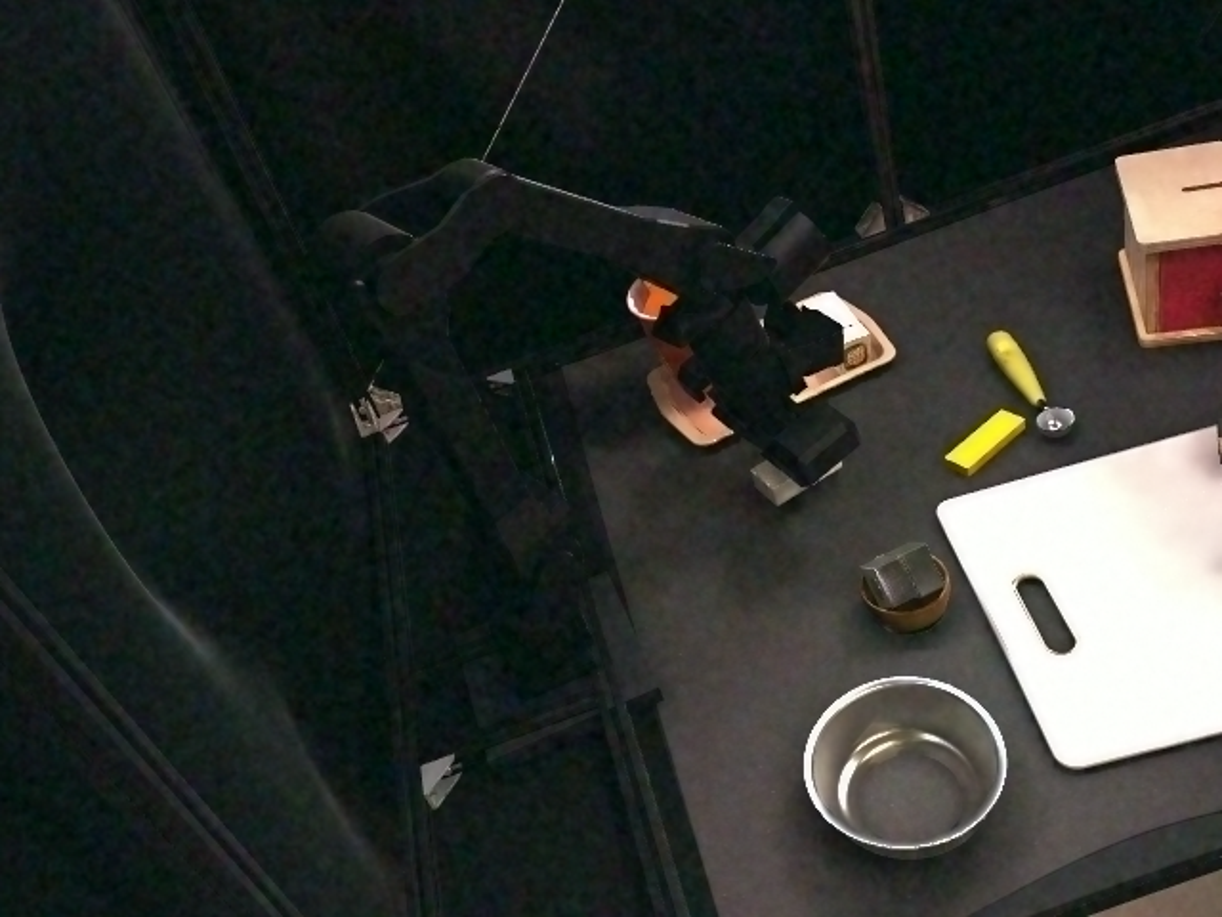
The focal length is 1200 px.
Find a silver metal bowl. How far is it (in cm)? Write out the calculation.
Pixel: (953, 715)
Endpoints: (826, 709), (984, 819)
Apparent size = √((984 − 826)² + (819 − 709)²) = 193 px
True size ≈ 12.7 cm
Distance from the camera = focal length × true size / apparent size = 1200 × 12.7 / 193 = 79.0 cm
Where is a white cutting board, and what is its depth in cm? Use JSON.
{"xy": [1140, 587], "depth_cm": 86.3}
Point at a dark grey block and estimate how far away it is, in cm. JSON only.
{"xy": [894, 593], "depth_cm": 87.2}
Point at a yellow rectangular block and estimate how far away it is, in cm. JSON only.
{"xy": [974, 444], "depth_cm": 101.4}
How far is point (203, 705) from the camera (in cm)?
60.6
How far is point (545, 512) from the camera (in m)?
0.851
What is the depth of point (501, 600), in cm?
89.6
